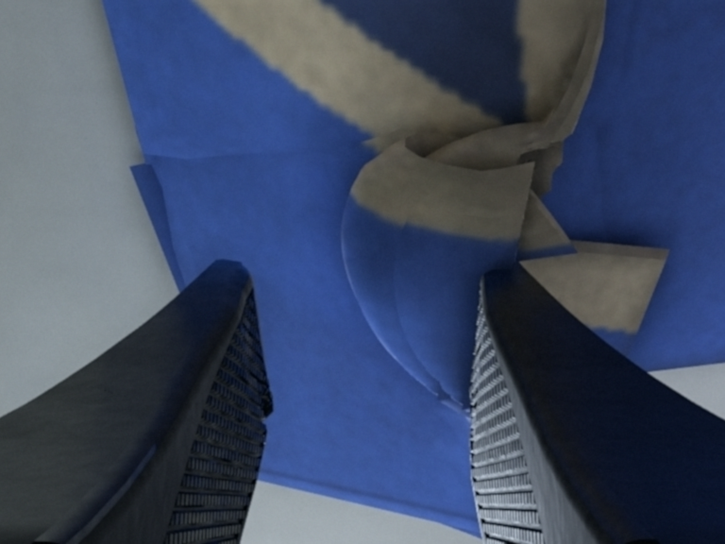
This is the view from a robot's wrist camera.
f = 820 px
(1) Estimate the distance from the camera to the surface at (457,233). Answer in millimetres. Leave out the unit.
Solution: 106
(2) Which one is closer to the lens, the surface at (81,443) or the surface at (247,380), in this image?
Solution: surface at (81,443)
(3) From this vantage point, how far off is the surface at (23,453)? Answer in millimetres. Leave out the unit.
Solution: 64
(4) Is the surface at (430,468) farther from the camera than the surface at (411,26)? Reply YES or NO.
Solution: YES
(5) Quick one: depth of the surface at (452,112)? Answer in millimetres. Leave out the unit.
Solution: 112
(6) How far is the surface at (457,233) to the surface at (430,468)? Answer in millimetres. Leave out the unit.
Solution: 60
